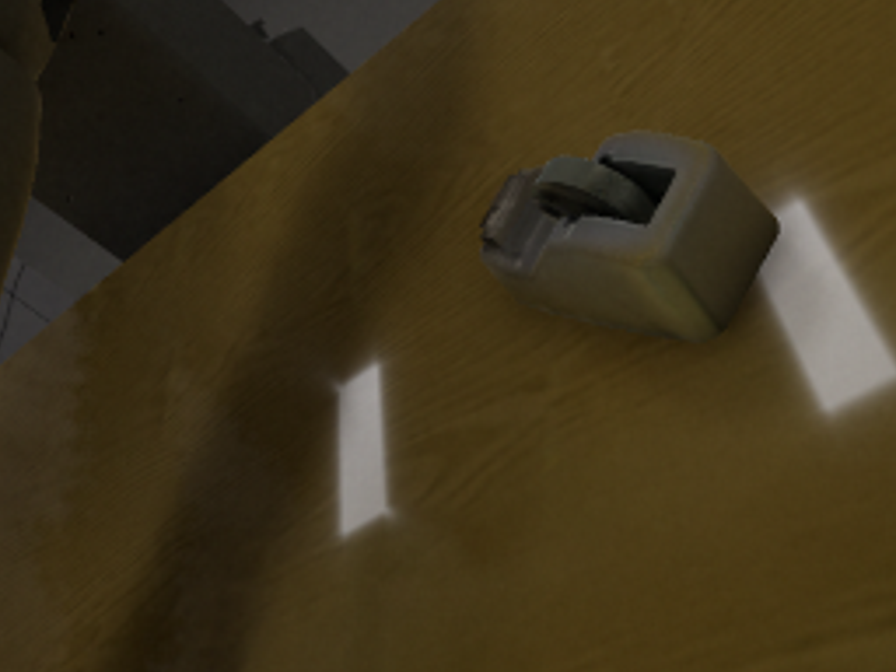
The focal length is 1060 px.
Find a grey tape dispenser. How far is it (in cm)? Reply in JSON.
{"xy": [600, 253], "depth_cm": 36.2}
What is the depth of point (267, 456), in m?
0.523
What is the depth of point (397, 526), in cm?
42.8
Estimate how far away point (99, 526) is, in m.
0.600
